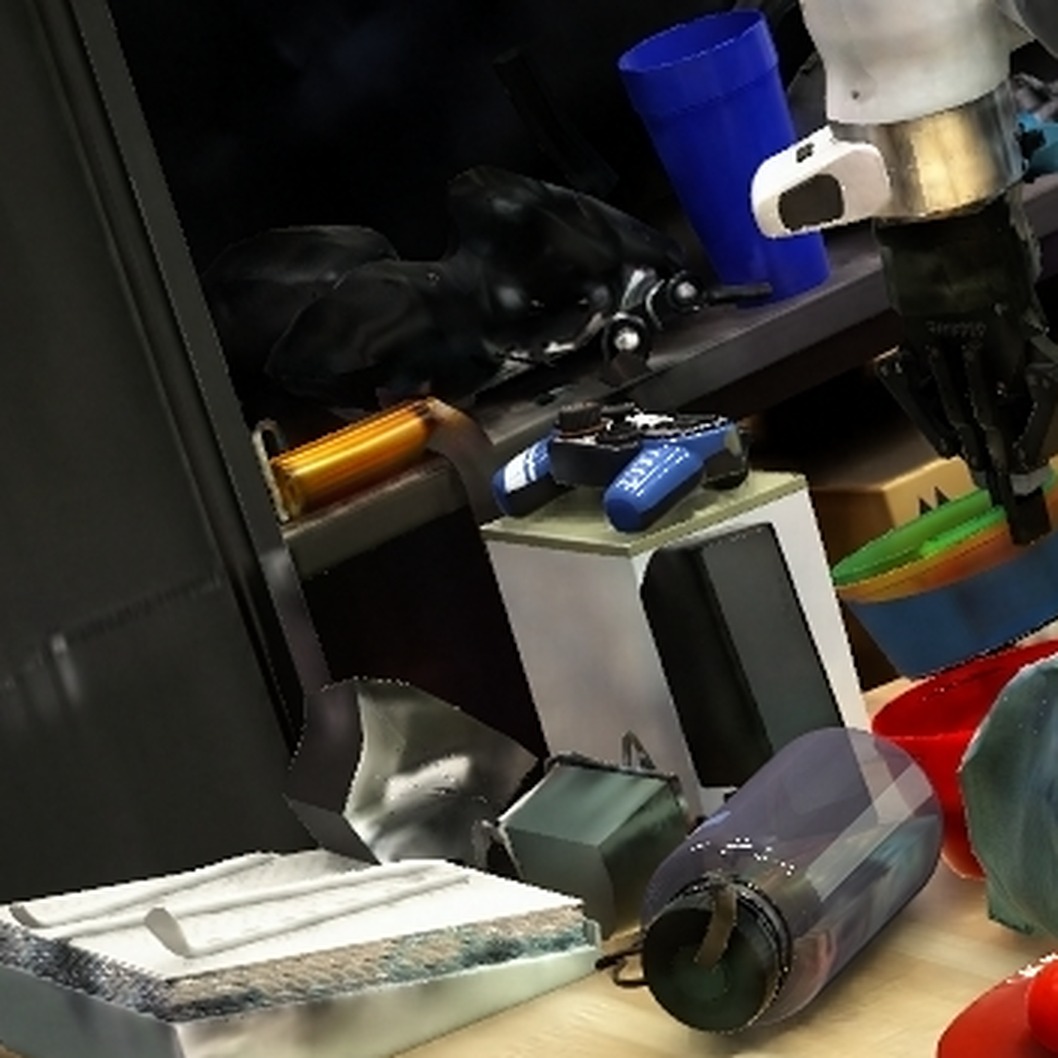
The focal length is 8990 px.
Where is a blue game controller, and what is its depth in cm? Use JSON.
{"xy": [644, 476], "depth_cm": 452.4}
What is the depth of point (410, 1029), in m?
4.316
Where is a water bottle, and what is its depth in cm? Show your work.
Position in the image: (828, 846)
Edge pixels: (729, 799), (871, 942)
Span in pixels = √((871 - 729)² + (942 - 799)²) = 202 px
Physical span ≈ 9.5 cm
Depth = focal length · physical span / span in pixels = 8990 · 9.5 / 202 = 422.8 cm
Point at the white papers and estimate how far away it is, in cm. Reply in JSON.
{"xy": [247, 981], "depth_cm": 428.7}
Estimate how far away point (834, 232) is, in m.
5.247
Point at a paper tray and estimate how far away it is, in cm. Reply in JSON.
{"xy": [139, 1047], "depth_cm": 432.7}
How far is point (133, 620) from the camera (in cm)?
485.7
